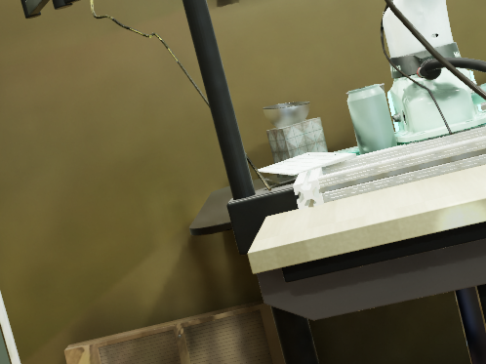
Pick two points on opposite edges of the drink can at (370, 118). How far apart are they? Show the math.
Physical size ≈ 6.6 cm
Edges: (352, 123), (390, 114)
Size in the image = √((390 - 352)² + (123 - 114)²) = 39 px
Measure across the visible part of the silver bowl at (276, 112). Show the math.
Physical size ≈ 11.0 cm
Edges: (266, 118), (309, 111)
Size in the image = √((309 - 266)² + (118 - 111)²) = 44 px
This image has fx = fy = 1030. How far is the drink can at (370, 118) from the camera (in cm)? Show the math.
Depth = focal length × physical size / size in the image = 1030 × 6.6 / 39 = 174.3 cm
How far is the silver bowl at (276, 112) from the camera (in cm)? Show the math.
Depth = focal length × physical size / size in the image = 1030 × 11.0 / 44 = 257.5 cm
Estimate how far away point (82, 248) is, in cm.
291.8
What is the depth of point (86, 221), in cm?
290.6
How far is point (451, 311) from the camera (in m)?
2.825
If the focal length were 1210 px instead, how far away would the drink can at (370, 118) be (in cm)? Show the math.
Depth = focal length × physical size / size in the image = 1210 × 6.6 / 39 = 204.8 cm
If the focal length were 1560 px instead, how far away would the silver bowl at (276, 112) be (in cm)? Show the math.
Depth = focal length × physical size / size in the image = 1560 × 11.0 / 44 = 390.0 cm
